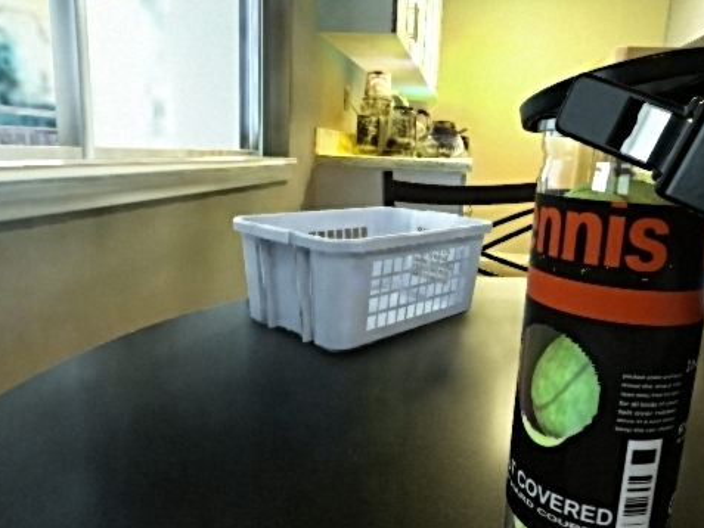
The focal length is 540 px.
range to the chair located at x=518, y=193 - 1399 millimeters
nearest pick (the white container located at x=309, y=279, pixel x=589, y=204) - pixel x=589, y=204
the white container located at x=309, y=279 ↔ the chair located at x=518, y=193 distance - 993 millimeters
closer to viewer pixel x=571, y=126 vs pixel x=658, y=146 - pixel x=658, y=146
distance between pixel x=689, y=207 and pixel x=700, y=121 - 22 millimeters
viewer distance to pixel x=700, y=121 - 134 millimeters
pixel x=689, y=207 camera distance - 138 millimeters
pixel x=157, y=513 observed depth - 310 millimeters
